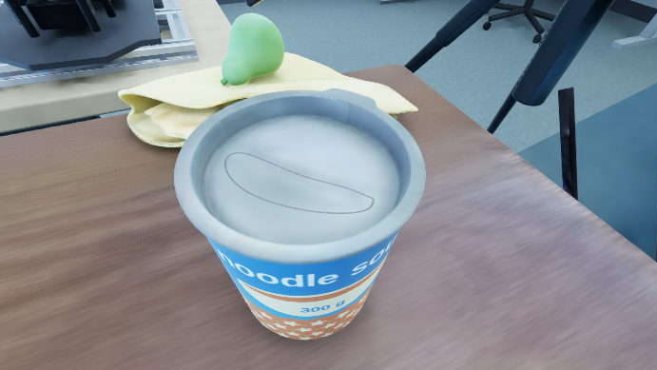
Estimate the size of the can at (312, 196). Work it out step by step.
Physical size ≈ 6.3 cm
Opposite edges: (220, 259), (408, 132)
Size in the image = √((408 − 220)² + (259 − 132)²) = 227 px
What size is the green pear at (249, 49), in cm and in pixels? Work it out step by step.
Physical size ≈ 3.9 cm
Opposite edges: (228, 49), (284, 49)
Size in the image = 284 − 228 = 56 px
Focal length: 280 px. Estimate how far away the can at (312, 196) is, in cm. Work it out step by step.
Distance from the camera = focal length × physical size ÷ size in the image = 280 × 6.3 ÷ 227 = 7.8 cm
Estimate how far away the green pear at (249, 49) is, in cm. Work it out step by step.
Distance from the camera = focal length × physical size ÷ size in the image = 280 × 3.9 ÷ 56 = 19.5 cm
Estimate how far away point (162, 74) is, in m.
0.298
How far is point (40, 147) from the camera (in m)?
0.191
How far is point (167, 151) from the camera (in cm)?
19.3
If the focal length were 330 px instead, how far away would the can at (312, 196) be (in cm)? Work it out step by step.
Distance from the camera = focal length × physical size ÷ size in the image = 330 × 6.3 ÷ 227 = 9.2 cm
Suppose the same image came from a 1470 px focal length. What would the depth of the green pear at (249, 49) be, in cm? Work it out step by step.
Distance from the camera = focal length × physical size ÷ size in the image = 1470 × 3.9 ÷ 56 = 102.4 cm
